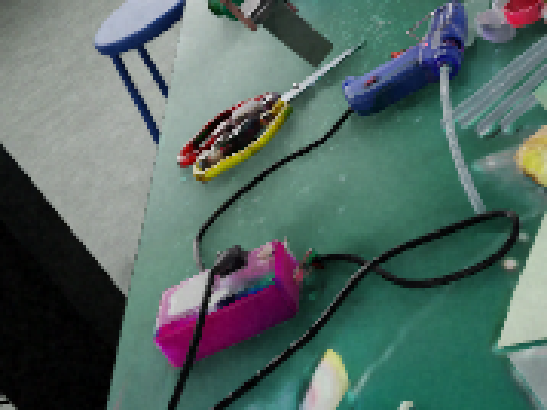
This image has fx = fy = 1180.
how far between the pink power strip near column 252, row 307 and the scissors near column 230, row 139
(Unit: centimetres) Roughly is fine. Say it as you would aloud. thirty centimetres
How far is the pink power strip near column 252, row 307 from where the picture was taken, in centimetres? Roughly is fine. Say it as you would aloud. seventy-eight centimetres
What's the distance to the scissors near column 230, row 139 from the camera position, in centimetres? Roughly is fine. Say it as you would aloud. one hundred five centimetres
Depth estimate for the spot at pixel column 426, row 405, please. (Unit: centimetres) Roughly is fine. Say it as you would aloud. sixty-five centimetres
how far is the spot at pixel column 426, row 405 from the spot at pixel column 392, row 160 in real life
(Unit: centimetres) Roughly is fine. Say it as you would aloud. twenty-eight centimetres
